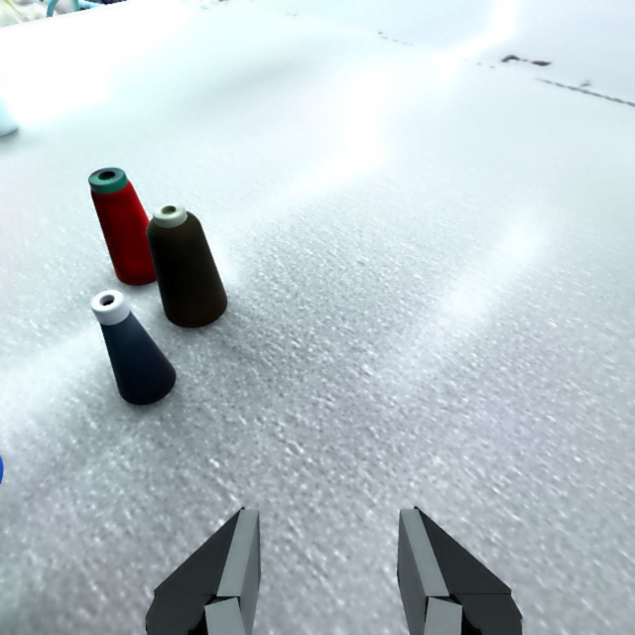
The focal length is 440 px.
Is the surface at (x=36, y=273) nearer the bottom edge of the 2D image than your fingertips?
No.
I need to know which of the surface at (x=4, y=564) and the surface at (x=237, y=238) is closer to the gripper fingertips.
The surface at (x=4, y=564).
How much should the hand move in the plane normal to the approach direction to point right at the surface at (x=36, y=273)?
Left by 0.276 m, up by 0.067 m.
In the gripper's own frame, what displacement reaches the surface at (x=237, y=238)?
Left by 0.088 m, up by 0.099 m, forward by 0.336 m.
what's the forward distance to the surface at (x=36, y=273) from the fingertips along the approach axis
0.294 m.
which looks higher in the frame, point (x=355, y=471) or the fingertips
Point (x=355, y=471).
